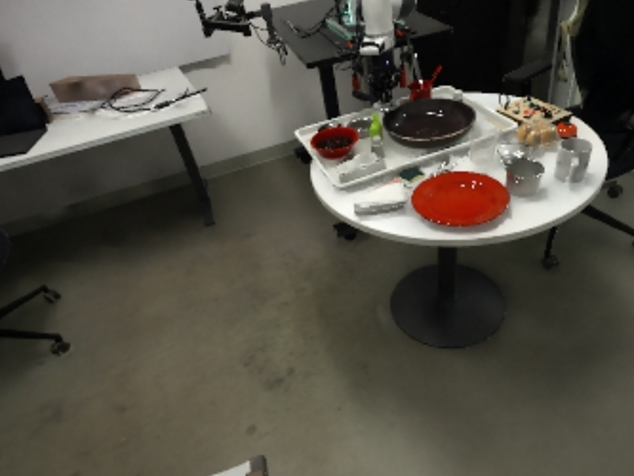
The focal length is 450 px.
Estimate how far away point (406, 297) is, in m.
1.97
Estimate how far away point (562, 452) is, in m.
1.42
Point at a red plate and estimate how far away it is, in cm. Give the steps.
Pixel: (480, 200)
Opposite edges: (411, 198), (509, 198)
Span in pixels = 509 - 411 = 98 px
Actual span ~ 25.7 cm
Distance = focal length * actual span / span in pixels = 450 * 25.7 / 98 = 118.0 cm
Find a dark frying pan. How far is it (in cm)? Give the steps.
Pixel: (435, 119)
Opposite edges: (384, 129), (475, 117)
Span in pixels = sqrt((475 - 384)**2 + (129 - 117)**2) = 92 px
Actual span ~ 30.7 cm
Distance = focal length * actual span / span in pixels = 450 * 30.7 / 92 = 150.2 cm
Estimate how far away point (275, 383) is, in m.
1.75
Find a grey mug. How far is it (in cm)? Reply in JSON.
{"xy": [572, 162], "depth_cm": 117.7}
